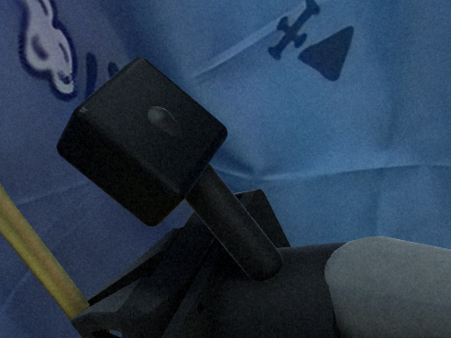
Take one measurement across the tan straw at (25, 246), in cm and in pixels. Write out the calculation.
Physical size ≈ 1.3 cm
Endpoints: (16, 253), (39, 237)
Size in pixels = √((39 - 16)² + (253 - 237)²) = 28 px
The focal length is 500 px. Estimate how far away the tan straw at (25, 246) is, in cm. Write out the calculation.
Distance from the camera = focal length × physical size / size in pixels = 500 × 1.3 / 28 = 23.2 cm
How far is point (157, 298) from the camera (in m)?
0.190
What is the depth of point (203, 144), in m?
0.161
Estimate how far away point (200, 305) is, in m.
0.179
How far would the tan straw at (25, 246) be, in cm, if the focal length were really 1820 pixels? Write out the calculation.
Distance from the camera = focal length × physical size / size in pixels = 1820 × 1.3 / 28 = 84.5 cm
